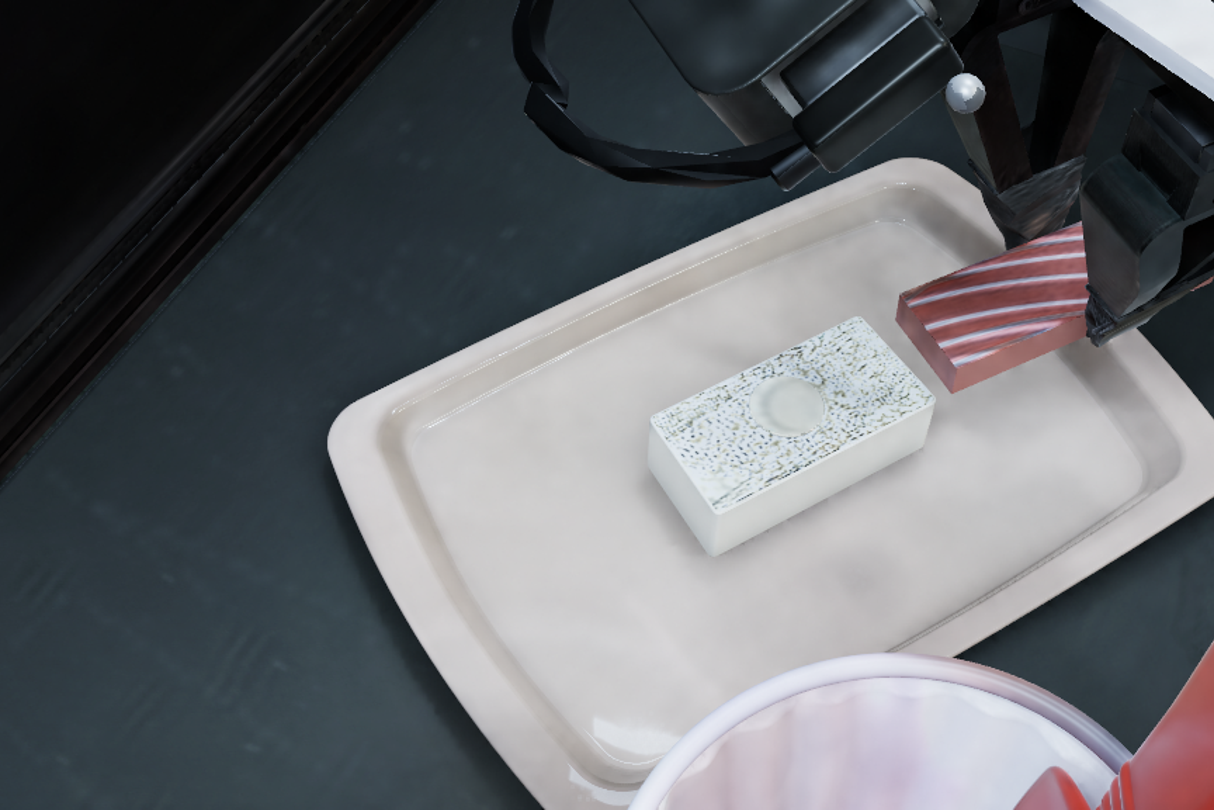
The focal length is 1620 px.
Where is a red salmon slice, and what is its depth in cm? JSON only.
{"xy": [984, 312], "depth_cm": 37.6}
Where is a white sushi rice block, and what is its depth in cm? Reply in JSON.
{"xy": [856, 400], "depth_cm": 43.9}
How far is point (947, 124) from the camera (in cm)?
54.5
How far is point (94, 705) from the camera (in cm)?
40.7
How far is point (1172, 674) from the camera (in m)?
0.421
